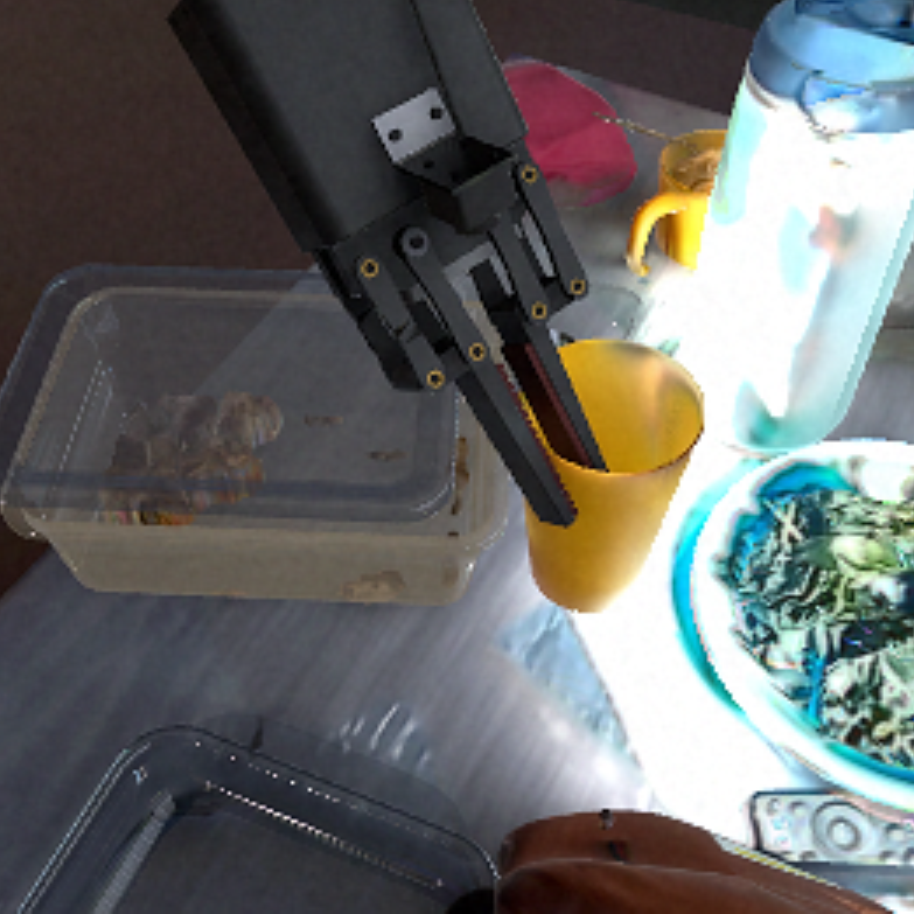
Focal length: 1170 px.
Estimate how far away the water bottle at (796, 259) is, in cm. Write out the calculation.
True size: about 10.7 cm
Edge pixels: (704, 233), (892, 287)
Size in pixels = sqrt((892 - 704)^2 + (287 - 233)^2) = 196 px
Depth = focal length * true size / size in pixels = 1170 * 10.7 / 196 = 63.9 cm
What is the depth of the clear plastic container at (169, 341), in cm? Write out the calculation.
True size: about 24.7 cm
Edge pixels: (3, 381), (458, 402)
Size in pixels = sqrt((458 - 3)^2 + (402 - 381)^2) = 455 px
Depth = focal length * true size / size in pixels = 1170 * 24.7 / 455 = 63.5 cm
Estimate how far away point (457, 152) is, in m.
0.402
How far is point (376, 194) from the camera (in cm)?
40.7
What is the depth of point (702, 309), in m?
0.695
